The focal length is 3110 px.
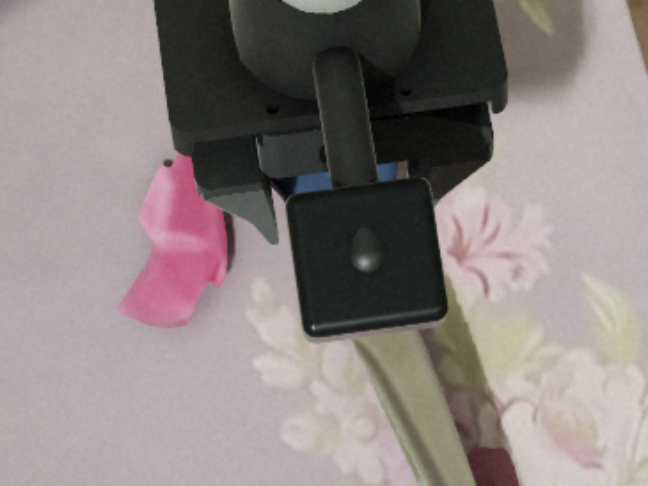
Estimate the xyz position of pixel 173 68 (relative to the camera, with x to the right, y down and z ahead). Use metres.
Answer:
(-0.045, -0.053, 0.935)

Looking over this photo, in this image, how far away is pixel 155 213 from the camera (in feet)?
3.462

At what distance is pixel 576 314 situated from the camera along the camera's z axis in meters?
1.048

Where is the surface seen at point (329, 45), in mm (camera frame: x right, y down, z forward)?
(2, -57, 903)

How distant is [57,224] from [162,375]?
0.064m

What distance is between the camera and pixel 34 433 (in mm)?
1038

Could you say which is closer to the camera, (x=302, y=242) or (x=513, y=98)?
(x=302, y=242)

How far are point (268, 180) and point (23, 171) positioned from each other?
100 mm

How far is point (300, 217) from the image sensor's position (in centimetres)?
88.1

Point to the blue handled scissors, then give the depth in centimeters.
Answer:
[414, 375], 100.5 centimeters

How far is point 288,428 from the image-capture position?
1.038 metres

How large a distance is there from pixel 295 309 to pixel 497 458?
0.085 m

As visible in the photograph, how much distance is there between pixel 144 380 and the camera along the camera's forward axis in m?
1.043

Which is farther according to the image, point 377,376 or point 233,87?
point 377,376

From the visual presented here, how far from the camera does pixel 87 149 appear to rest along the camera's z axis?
1.065m

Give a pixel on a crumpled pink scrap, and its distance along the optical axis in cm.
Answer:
(189, 240), 104.9 cm

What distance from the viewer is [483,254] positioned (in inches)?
41.51

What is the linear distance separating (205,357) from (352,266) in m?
0.175

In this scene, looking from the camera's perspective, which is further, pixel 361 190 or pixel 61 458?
pixel 61 458
